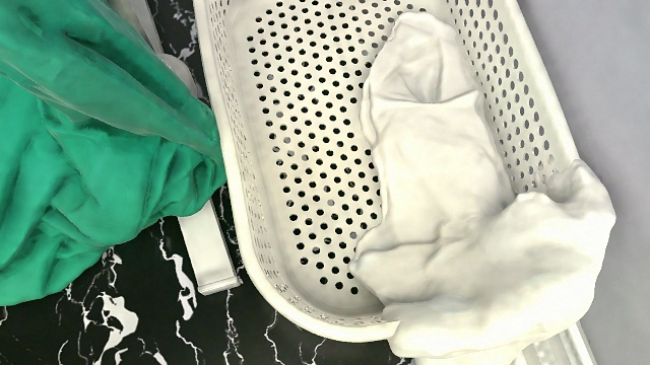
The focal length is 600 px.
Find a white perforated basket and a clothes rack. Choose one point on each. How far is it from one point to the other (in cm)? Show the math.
White perforated basket: at (256, 193), depth ≈ 45.7 cm
Clothes rack: at (212, 273), depth ≈ 45.3 cm
Offset across the image ≈ 6.9 cm
Depth offset = 45.7 - 45.3 = 0.4 cm
Total distance = sqrt(offset across the image^2 + depth offset^2) = sqrt(6.9^2 + 0.4^2) = 6.9 cm
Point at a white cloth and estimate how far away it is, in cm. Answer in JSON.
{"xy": [485, 281], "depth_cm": 39.9}
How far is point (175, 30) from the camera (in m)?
0.545
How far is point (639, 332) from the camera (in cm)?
43.5
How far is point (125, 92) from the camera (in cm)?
31.2
